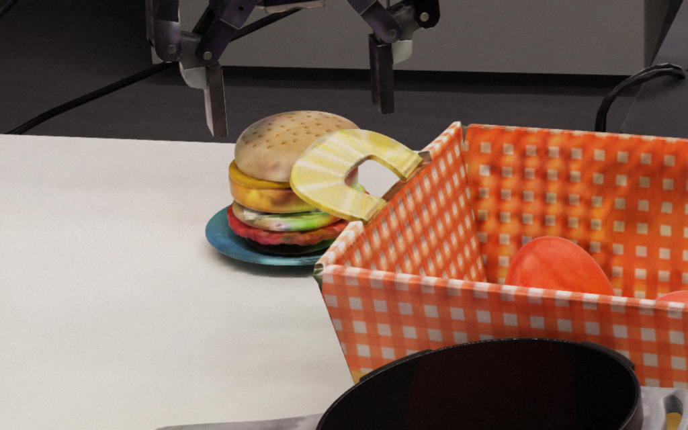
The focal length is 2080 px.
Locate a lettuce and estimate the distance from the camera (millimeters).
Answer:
(299,222), 1046 millimeters

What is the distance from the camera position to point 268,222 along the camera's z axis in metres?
1.051

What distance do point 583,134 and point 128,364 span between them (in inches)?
9.22

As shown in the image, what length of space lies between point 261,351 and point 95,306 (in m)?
0.103

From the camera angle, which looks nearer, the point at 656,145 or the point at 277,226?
the point at 656,145

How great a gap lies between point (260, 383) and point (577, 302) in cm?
21.6

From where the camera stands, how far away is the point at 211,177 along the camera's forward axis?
1185 mm

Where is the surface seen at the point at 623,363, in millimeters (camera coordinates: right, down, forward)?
(98, 52, 730)

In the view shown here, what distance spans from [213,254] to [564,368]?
1.160 ft

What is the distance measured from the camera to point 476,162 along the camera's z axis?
3.111 ft

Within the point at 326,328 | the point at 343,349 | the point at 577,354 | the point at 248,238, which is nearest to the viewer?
the point at 577,354

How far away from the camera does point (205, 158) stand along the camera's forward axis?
121.5 centimetres

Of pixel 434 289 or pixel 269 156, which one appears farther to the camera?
pixel 269 156

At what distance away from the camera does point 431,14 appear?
1045 millimetres

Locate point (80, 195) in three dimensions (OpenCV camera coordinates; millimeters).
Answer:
(-148, -11, 1169)

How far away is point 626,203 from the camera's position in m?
0.927

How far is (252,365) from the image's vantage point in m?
0.954

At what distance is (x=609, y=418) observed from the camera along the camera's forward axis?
751 millimetres
